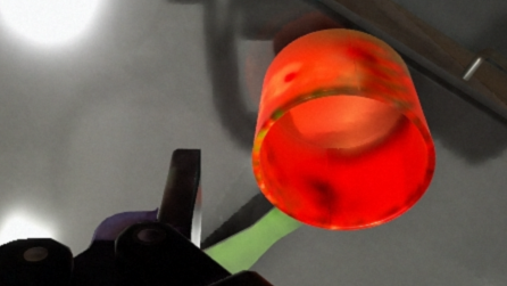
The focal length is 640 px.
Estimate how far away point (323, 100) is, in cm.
23.6
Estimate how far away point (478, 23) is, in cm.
117.9
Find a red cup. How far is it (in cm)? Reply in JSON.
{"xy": [321, 114], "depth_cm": 23.9}
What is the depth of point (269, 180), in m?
0.21
